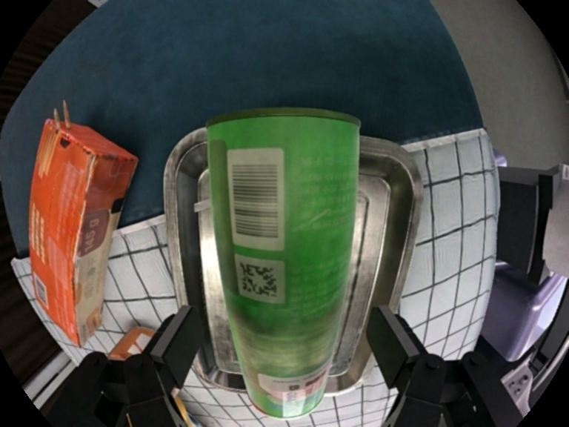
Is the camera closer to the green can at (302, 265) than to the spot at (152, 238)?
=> yes
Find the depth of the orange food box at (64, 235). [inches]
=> 3.9 inches
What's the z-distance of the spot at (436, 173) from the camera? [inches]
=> 5.7 inches
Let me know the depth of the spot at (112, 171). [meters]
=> 0.114 meters
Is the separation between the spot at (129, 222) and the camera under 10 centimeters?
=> no
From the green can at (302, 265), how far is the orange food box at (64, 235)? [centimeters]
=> 16.8 centimeters
